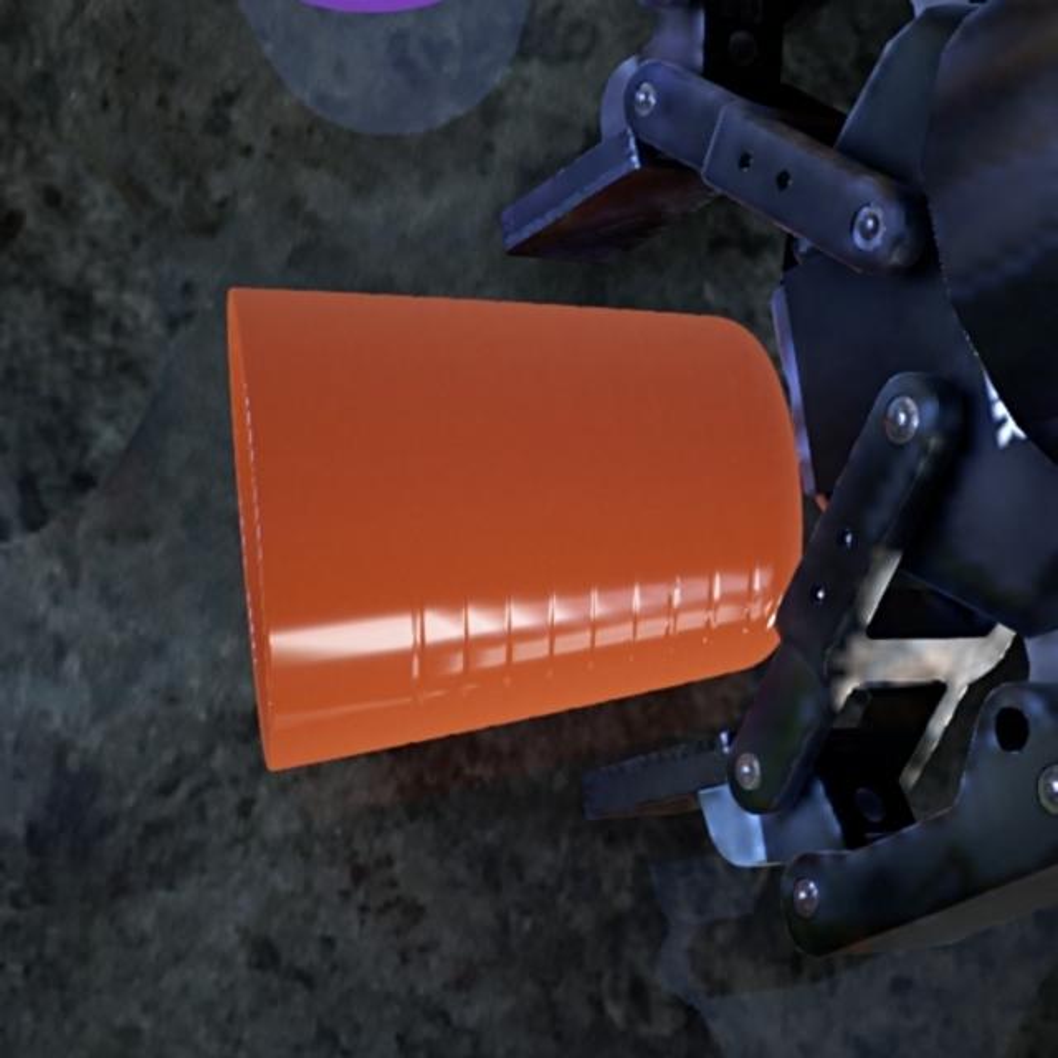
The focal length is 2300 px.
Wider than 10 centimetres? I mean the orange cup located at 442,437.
No
